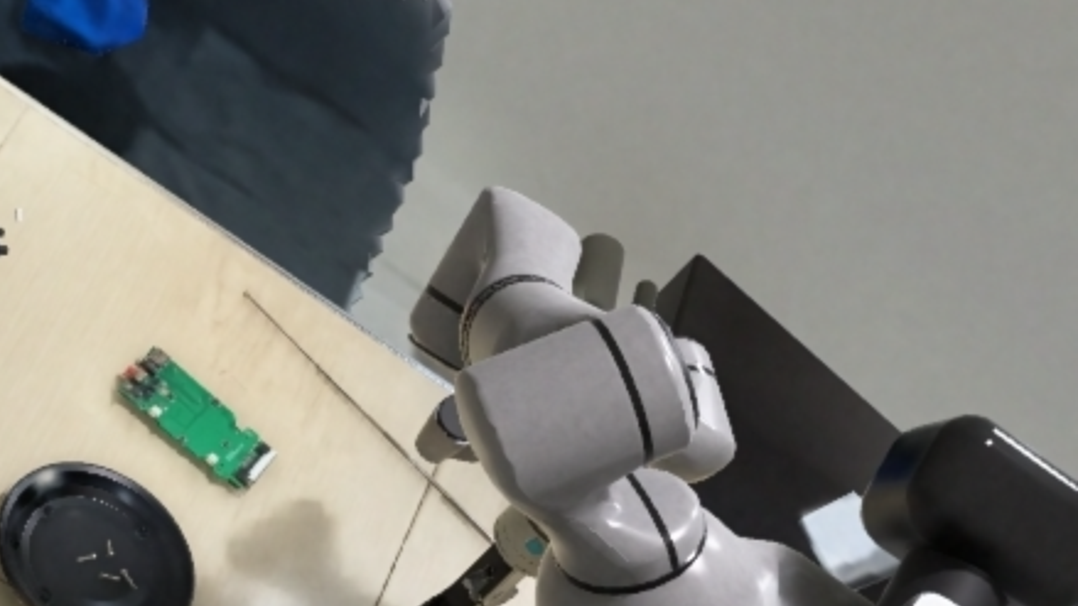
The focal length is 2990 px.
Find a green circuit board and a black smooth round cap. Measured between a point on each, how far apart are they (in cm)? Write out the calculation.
Green circuit board: pixel (202, 418), depth ≈ 216.4 cm
Black smooth round cap: pixel (25, 538), depth ≈ 203.0 cm
Difference in the image plane ≈ 13.9 cm
Depth difference = 216.4 − 203.0 = 13.4 cm
Total distance = √(difference in the image plane² + depth difference²) = √(13.9² + 13.4²) = 19.3 cm
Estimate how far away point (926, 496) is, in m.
1.56
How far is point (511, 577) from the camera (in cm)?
207.5
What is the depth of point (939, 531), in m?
1.56
